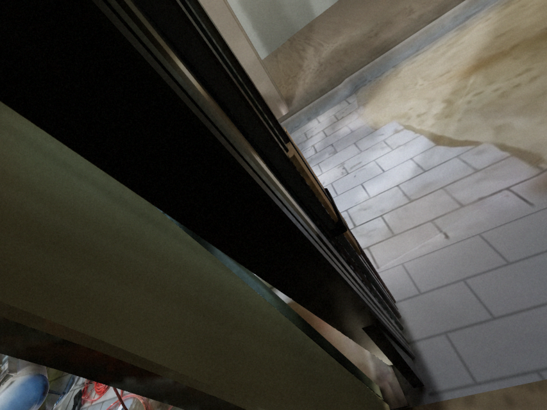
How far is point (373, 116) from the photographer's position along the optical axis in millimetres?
1501

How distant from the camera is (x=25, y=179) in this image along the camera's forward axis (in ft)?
0.46

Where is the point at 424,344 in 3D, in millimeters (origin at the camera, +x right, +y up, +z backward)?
(382, -356, -691)

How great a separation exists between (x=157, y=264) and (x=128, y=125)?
0.377 ft

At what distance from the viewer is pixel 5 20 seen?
0.311ft

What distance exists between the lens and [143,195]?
0.17m

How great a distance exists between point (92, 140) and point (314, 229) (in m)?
0.22

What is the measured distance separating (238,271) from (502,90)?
53.63 inches

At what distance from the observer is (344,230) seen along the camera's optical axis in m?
0.39

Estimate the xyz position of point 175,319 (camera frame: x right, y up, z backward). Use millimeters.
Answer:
(-76, -88, -192)

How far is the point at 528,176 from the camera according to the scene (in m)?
0.84

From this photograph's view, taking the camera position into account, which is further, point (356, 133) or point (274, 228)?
point (356, 133)

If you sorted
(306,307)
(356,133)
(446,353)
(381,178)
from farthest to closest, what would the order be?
(356,133)
(381,178)
(446,353)
(306,307)

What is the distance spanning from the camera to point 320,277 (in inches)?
11.48

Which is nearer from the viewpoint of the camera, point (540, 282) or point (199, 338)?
point (199, 338)

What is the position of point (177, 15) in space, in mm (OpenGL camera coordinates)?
(-65, 128, -169)

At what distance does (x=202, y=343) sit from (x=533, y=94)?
1.40m

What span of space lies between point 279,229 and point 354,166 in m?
1.18

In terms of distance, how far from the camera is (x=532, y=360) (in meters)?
0.58

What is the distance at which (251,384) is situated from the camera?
9.31 inches

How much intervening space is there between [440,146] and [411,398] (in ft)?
2.98

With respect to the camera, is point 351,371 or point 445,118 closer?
point 351,371

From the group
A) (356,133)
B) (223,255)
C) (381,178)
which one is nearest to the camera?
(223,255)
